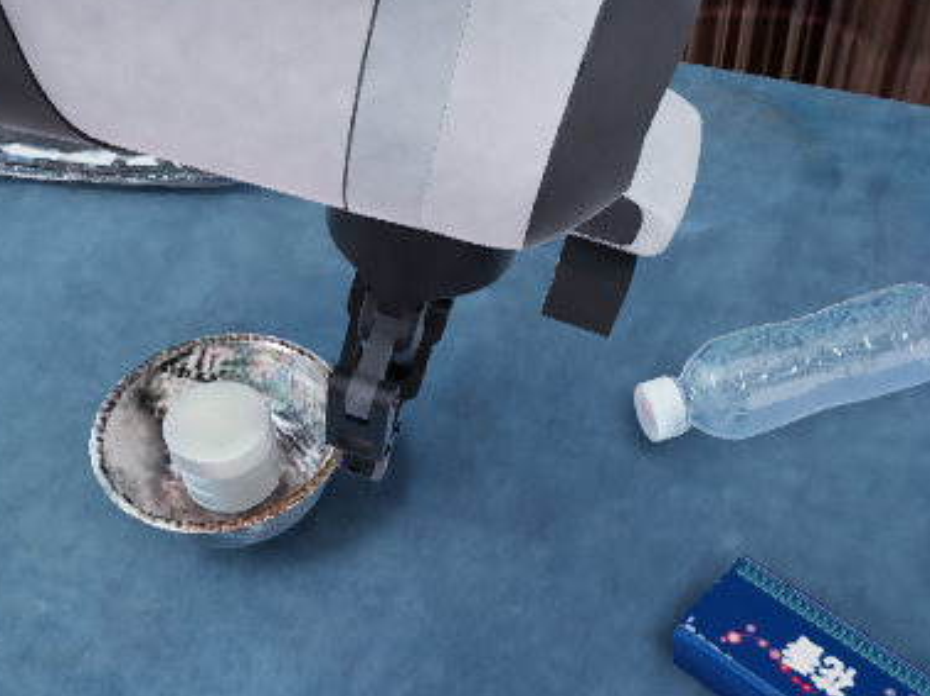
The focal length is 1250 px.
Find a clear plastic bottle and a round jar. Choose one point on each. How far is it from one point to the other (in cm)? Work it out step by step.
Clear plastic bottle: pixel (867, 331), depth ≈ 67.0 cm
Round jar: pixel (260, 477), depth ≈ 64.9 cm
Gap across the image ≈ 32.9 cm
Depth gap = 67.0 − 64.9 = 2.1 cm
Distance = √(gap across the image² + depth gap²) = √(32.9² + 2.1²) = 33.0 cm
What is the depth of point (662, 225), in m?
0.411
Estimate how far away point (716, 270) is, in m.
0.773
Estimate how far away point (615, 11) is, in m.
0.271
